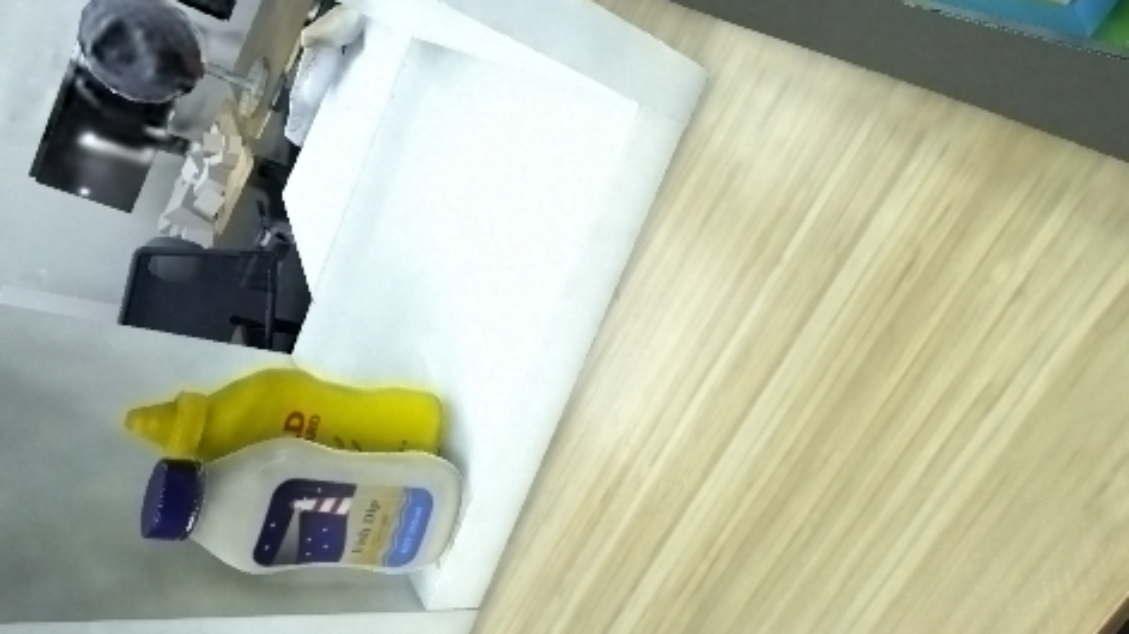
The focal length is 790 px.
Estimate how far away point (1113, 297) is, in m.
0.281
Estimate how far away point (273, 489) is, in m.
0.416
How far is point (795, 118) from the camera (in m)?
0.416
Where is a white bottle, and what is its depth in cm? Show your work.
Position in the image: (355, 520)
Opposite edges: (191, 506), (461, 506)
Span in pixels = 461 - 191 = 270 px
Actual span ≈ 14.8 cm
Depth = focal length · actual span / span in pixels = 790 · 14.8 / 270 = 43.3 cm
